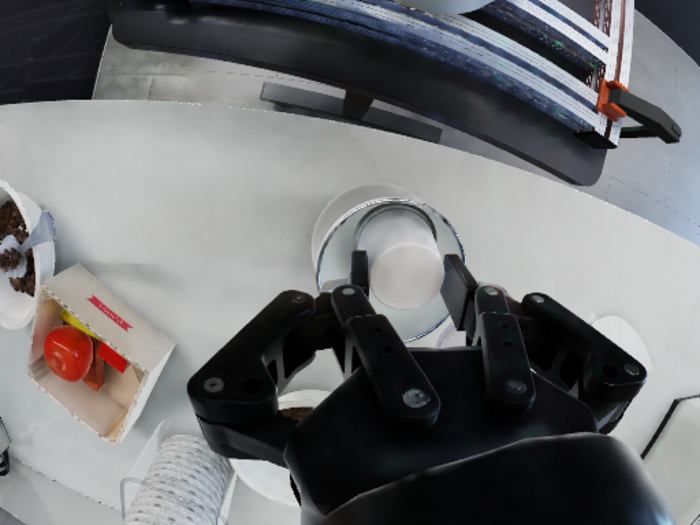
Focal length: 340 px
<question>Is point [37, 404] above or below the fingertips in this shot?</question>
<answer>below</answer>
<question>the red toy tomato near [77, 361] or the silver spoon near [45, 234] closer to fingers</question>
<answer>silver spoon</answer>
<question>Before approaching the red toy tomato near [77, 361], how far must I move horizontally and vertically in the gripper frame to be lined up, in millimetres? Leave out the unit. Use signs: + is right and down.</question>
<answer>-277, 107</answer>
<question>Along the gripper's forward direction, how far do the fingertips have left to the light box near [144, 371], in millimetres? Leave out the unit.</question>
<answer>24</answer>
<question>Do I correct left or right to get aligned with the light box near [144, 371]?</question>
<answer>left</answer>
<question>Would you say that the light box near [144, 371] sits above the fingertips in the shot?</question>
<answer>no</answer>
